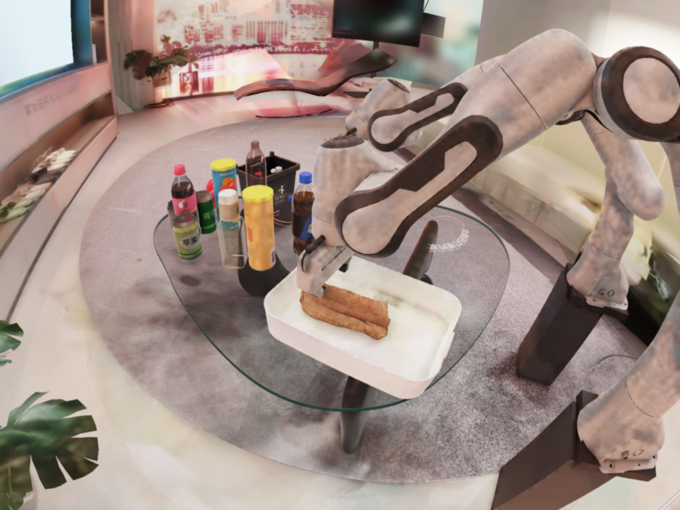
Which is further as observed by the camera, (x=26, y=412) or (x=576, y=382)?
(x=576, y=382)

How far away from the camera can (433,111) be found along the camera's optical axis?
69.6 centimetres

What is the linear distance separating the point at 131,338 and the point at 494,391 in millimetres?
1275

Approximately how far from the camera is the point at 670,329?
35.6 cm

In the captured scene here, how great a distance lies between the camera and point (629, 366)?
1.046m

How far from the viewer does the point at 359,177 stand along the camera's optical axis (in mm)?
526

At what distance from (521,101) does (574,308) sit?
75.9 cm

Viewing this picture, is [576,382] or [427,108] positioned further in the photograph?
[576,382]

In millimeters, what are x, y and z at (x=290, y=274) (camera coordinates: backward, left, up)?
(-723, 104, -42)

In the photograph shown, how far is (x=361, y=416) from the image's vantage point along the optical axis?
66.8cm

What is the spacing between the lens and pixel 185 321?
1.177 meters

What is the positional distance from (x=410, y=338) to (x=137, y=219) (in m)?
1.701

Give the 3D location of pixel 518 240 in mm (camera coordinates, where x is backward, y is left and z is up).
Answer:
(-1776, -1004, 82)

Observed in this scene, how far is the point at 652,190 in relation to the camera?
0.550 m

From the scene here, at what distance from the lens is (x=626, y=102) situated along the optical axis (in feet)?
0.773

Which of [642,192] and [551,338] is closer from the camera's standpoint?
[642,192]

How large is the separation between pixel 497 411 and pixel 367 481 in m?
0.466
